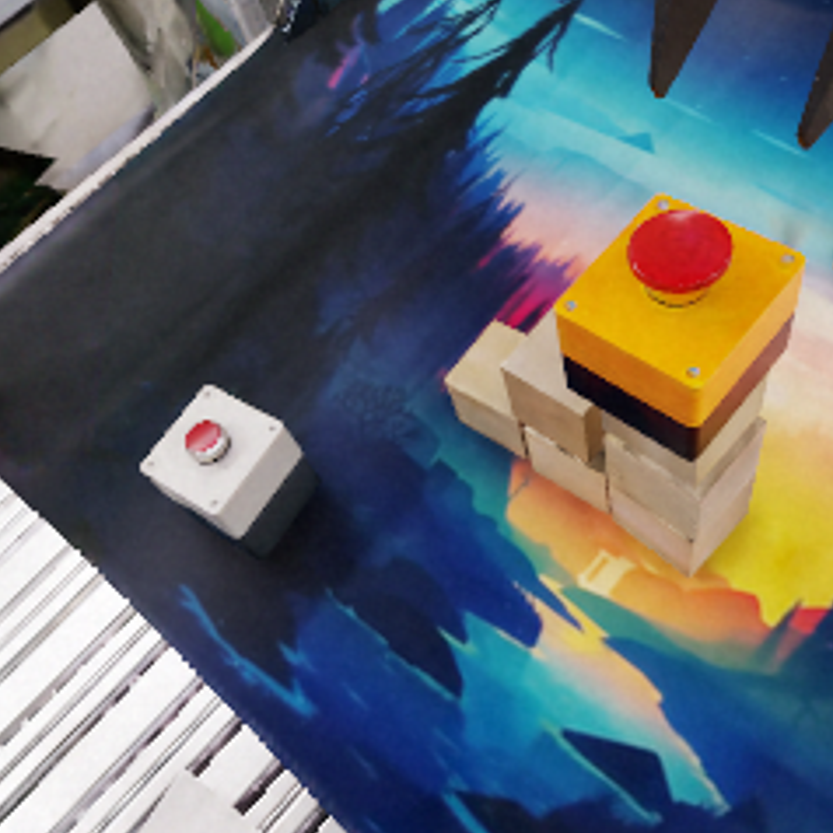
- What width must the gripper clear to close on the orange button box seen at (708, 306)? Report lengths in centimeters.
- My estimate is 8.9 cm.
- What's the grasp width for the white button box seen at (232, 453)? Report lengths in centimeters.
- About 10.6 cm.
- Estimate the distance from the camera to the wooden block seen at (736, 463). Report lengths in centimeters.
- Around 44.8 cm.
